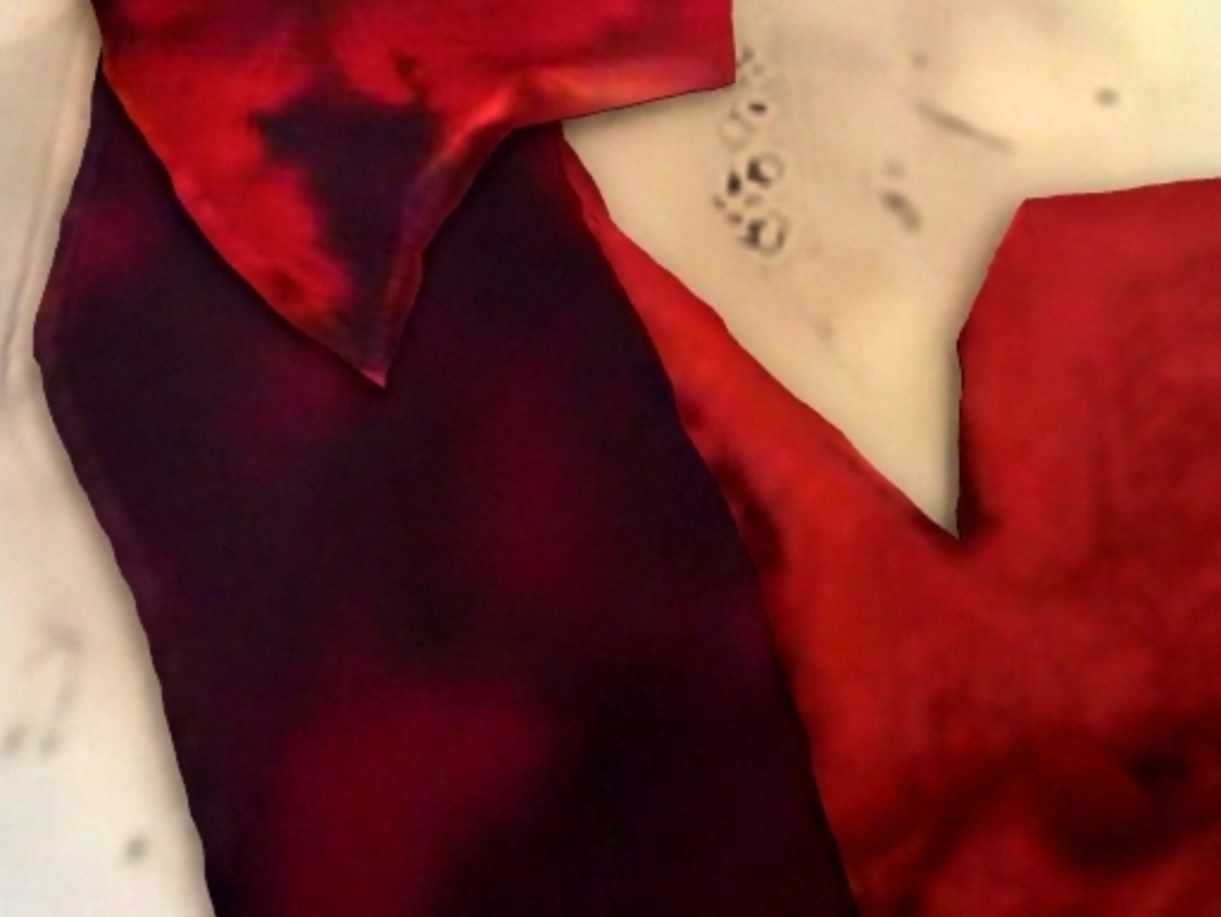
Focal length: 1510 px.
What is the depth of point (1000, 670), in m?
0.370
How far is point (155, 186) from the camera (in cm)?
44.7
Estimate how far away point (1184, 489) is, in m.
0.386
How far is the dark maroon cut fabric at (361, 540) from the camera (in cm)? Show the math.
True span: about 15.4 cm
Endpoints: (135, 605), (694, 445)
Span in the image = sqrt((694 - 135)^2 + (605 - 445)^2) = 581 px
Distance = focal length * true span / span in the image = 1510 * 15.4 / 581 = 40.0 cm
